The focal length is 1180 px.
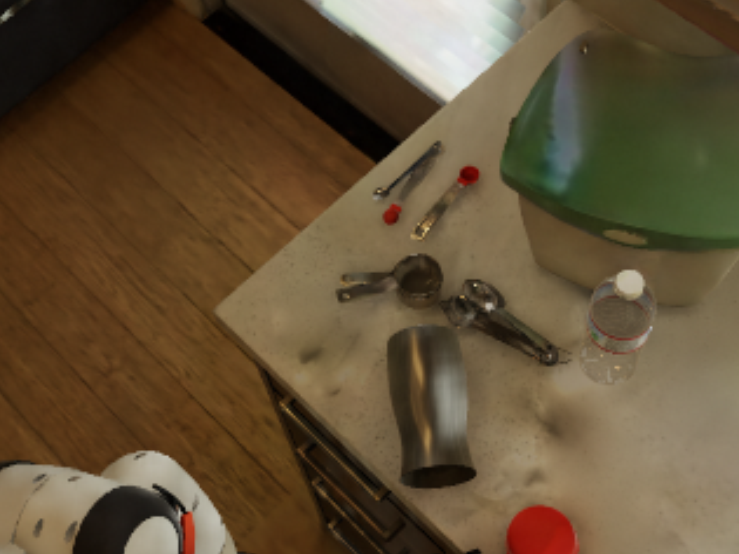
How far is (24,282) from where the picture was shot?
2485mm

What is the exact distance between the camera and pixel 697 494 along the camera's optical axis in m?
1.248

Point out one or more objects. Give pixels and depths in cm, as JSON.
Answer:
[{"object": "red measuring cup", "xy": [540, 543], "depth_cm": 120.0}, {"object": "bin", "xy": [597, 179], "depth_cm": 117.6}]

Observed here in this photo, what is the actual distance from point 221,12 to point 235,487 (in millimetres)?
1151

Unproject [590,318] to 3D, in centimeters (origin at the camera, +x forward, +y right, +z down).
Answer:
(120.6, 22.3, 4.2)

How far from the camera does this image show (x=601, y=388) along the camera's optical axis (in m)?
1.309

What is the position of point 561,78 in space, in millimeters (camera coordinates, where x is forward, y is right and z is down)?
(1224, 197, -204)

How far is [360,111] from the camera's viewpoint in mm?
2604

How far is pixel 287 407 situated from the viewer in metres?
1.402

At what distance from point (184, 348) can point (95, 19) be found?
0.781 m

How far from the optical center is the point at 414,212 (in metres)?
1.430

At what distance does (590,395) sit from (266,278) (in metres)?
0.400

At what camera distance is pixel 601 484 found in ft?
4.133

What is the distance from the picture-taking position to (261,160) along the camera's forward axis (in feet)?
8.463
